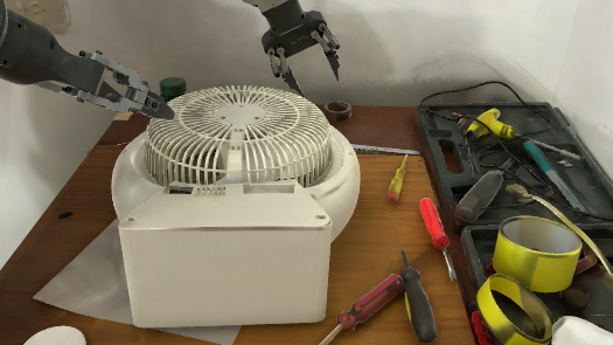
the white appliance @ x=235, y=262 vs the large yellow tape roll @ x=527, y=235 farther	the large yellow tape roll
foreground pick, the spot at pixel x=112, y=317 vs the spot at pixel x=274, y=225	the spot at pixel x=274, y=225
the round white disc @ x=51, y=343 / the large yellow tape roll @ x=527, y=235 distance	0.51 m
the spot at pixel x=527, y=234 vs the round white disc @ x=51, y=343 closest	the round white disc @ x=51, y=343
the spot at pixel x=298, y=285 depth estimate	0.51 m
